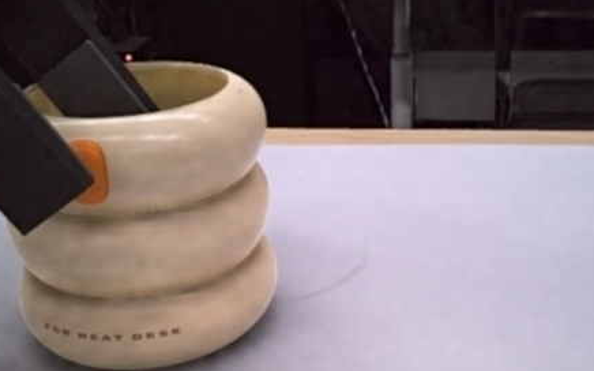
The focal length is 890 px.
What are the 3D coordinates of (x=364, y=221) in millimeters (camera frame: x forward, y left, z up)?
(455, -34, -18)

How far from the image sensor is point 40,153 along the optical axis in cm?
26.4

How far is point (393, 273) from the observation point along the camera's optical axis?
1.313 ft

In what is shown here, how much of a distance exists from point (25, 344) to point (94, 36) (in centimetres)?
12.9

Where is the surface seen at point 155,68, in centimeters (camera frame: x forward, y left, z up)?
(38.1, 6.0, 4.9)

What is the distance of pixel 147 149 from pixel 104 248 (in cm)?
3.9

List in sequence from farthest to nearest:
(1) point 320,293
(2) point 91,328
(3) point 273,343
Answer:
1. (1) point 320,293
2. (3) point 273,343
3. (2) point 91,328

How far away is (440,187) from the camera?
0.49 meters

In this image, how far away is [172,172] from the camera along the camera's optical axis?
0.30 metres

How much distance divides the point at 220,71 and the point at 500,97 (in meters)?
0.86

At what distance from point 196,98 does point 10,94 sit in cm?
13.6

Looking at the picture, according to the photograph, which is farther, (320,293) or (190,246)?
(320,293)

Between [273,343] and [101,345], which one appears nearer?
[101,345]

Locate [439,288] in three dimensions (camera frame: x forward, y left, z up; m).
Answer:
(0.385, -0.062, -0.045)

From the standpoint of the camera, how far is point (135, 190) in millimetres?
303

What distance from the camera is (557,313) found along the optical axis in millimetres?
360

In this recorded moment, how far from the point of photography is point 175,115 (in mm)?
309

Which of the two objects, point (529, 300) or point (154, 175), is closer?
point (154, 175)

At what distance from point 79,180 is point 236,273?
0.09 meters

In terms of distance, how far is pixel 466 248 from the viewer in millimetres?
419

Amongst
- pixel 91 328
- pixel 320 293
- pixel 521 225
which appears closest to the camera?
pixel 91 328

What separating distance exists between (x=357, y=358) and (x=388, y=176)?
0.19 meters

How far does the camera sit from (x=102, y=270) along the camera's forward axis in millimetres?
313
